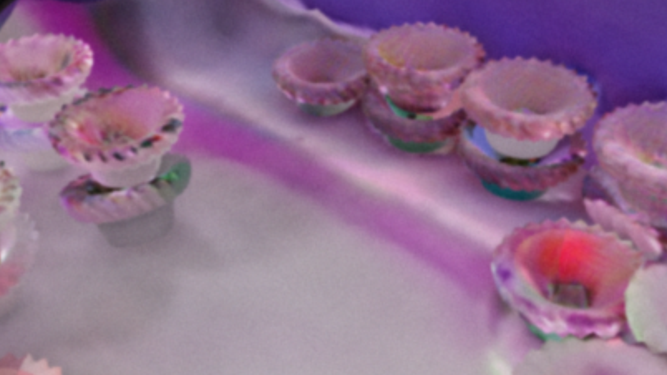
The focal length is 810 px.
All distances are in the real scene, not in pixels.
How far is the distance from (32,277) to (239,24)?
0.25 meters

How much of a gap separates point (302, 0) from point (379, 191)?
0.18 metres

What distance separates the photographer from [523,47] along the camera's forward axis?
1.386 feet

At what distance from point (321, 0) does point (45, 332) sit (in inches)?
11.13

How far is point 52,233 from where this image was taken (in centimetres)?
38.8

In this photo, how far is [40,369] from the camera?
28.5 cm

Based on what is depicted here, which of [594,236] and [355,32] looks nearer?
[594,236]

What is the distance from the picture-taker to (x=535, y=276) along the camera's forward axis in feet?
1.10

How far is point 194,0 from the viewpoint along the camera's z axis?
54.2 centimetres

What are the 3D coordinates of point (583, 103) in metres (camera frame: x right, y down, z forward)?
(0.111, -0.038, 0.365)

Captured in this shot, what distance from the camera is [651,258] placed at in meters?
0.36

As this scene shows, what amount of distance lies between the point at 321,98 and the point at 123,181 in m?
0.12

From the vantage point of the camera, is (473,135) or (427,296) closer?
(427,296)

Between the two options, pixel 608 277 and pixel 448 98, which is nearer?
pixel 608 277

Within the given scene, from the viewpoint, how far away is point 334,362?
1.060 feet

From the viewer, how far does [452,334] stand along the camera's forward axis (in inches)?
13.17

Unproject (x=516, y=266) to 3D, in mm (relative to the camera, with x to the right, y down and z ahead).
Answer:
(73, 31, 326)
